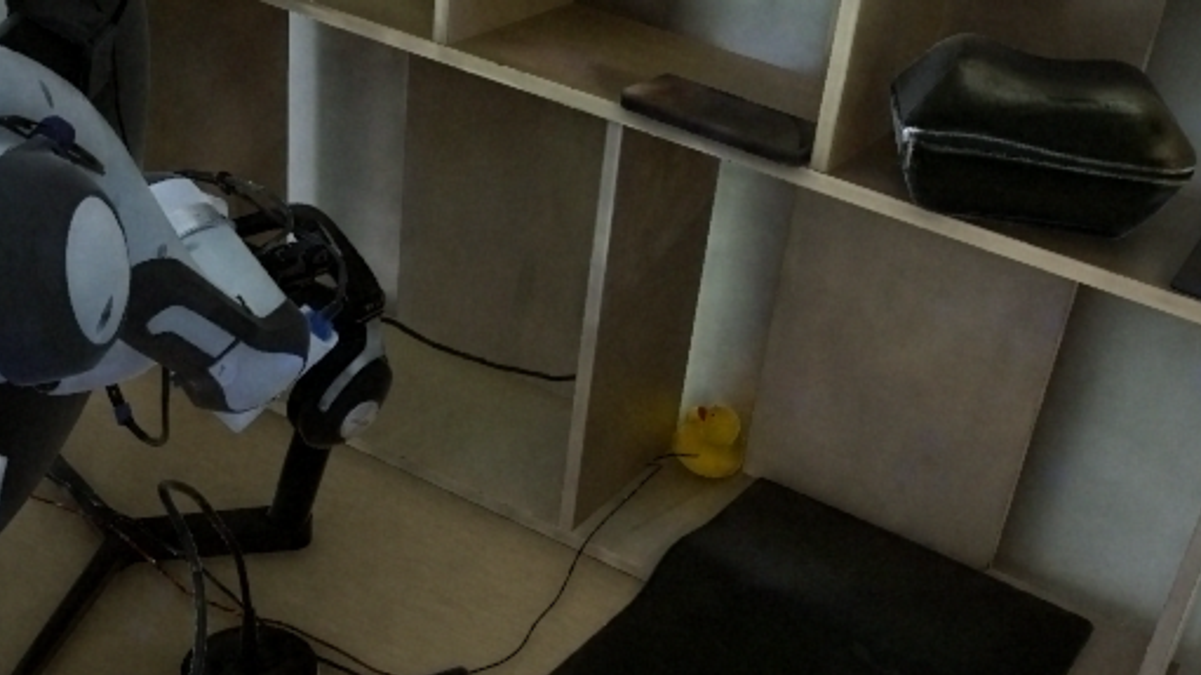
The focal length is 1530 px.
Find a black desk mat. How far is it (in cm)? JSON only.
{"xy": [835, 669], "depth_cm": 148.6}
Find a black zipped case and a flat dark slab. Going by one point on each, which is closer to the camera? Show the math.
Black zipped case: at (1105, 182), depth ≈ 120.3 cm
Flat dark slab: at (678, 92), depth ≈ 136.9 cm
Compare the depths: 120.3 < 136.9
Closer: black zipped case
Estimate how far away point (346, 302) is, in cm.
142.2
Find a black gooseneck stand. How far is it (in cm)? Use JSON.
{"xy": [278, 662], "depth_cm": 137.7}
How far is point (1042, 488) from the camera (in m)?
1.64
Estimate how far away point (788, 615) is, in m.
1.53
